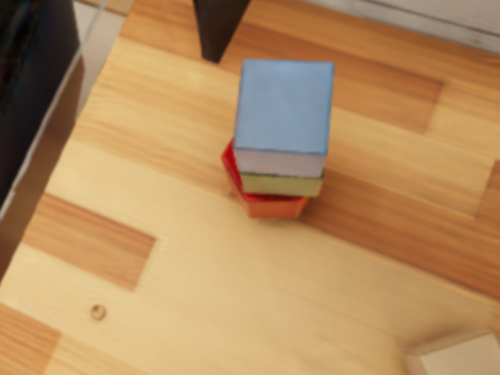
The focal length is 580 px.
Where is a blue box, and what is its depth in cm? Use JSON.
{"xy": [294, 118], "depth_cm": 17.6}
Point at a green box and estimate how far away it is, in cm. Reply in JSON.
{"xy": [261, 184], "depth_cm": 21.7}
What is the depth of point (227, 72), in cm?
29.0
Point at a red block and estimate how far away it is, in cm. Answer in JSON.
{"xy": [251, 201], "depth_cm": 23.4}
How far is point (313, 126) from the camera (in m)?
0.17
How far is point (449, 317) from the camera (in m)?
0.25
